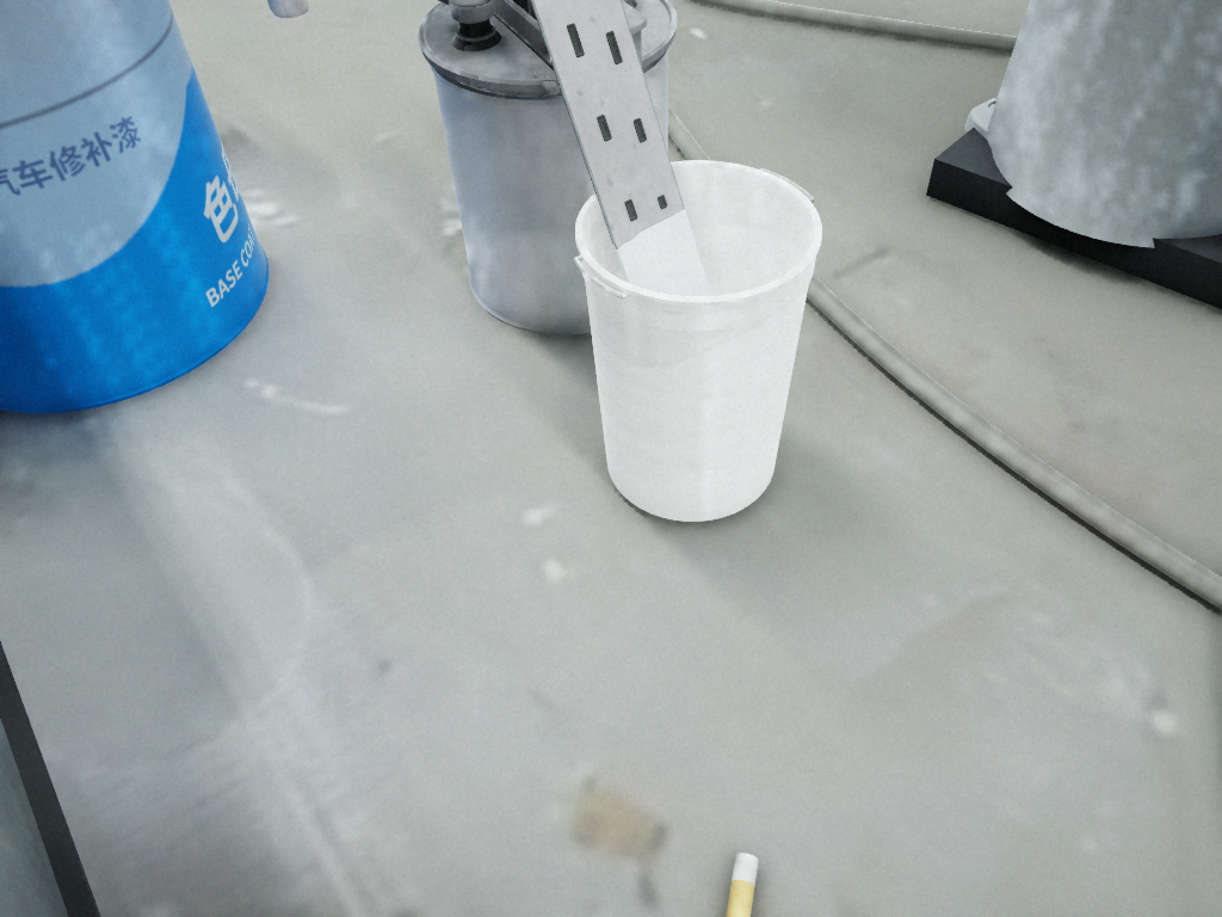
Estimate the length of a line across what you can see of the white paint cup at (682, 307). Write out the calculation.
Physical size ≈ 14.0 cm
Edge pixels: (641, 508), (713, 161)
Apparent size = sqrt((713 - 641)^2 + (508 - 161)^2) = 354 px
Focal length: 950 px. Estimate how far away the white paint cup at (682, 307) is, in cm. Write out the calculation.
Depth = focal length * physical size / apparent size = 950 * 14.0 / 354 = 37.6 cm
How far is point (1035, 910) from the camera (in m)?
0.29
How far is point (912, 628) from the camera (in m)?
0.36
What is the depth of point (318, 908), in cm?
30.3
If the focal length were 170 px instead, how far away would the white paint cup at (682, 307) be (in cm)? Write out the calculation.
Depth = focal length * physical size / apparent size = 170 * 14.0 / 354 = 6.7 cm
